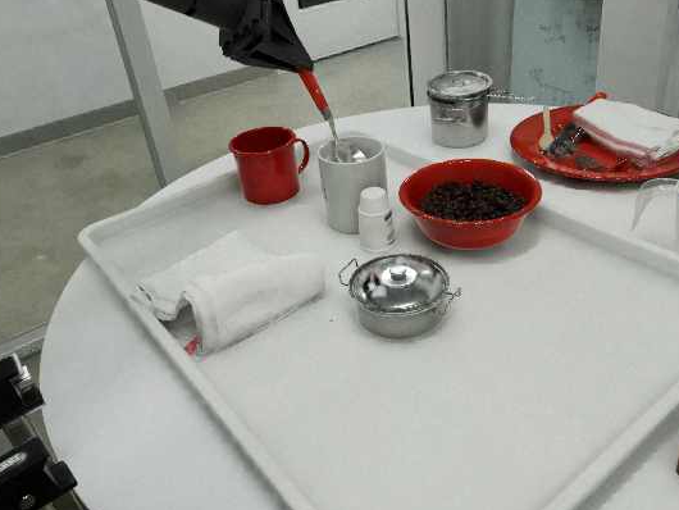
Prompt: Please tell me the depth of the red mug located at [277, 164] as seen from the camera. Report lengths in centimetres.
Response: 83.0 centimeters

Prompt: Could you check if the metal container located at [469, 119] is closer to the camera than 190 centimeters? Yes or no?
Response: yes

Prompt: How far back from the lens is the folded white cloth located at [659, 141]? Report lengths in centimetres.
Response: 82.7 centimeters

